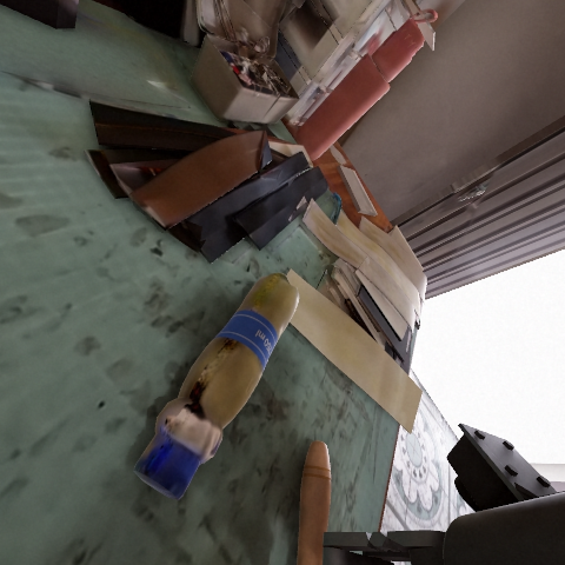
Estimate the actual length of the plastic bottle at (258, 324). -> Around 5.7 inches, longest side.
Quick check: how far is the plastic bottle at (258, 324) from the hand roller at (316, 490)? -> ~5.4 inches
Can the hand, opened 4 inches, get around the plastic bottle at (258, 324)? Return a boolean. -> true
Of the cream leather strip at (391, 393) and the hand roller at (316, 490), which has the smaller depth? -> Pretty sure it's the hand roller.
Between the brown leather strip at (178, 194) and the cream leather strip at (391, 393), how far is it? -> That's roughly 13.8 inches.
